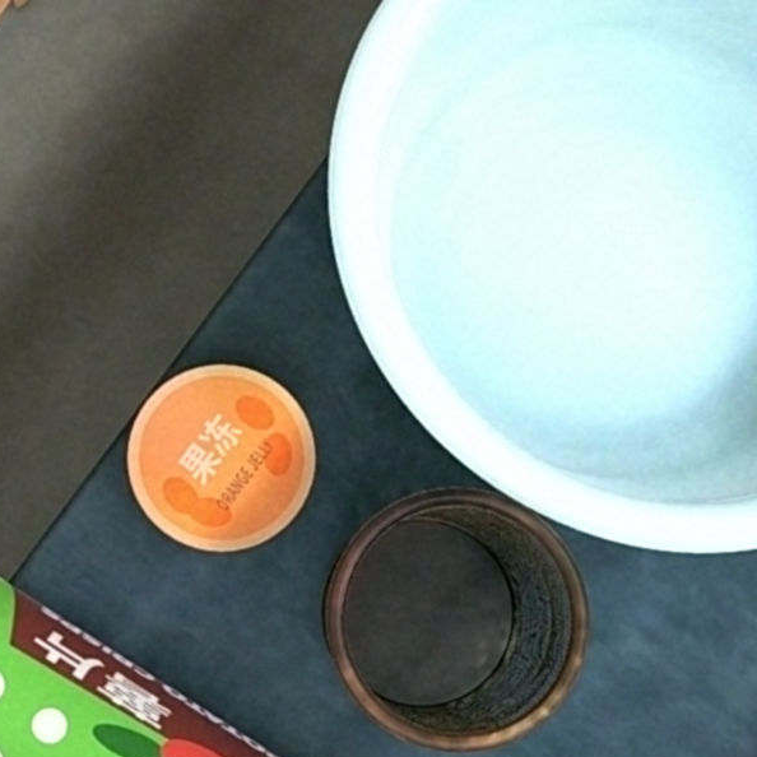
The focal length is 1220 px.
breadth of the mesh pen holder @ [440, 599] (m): 0.096
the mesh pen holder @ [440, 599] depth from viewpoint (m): 0.544
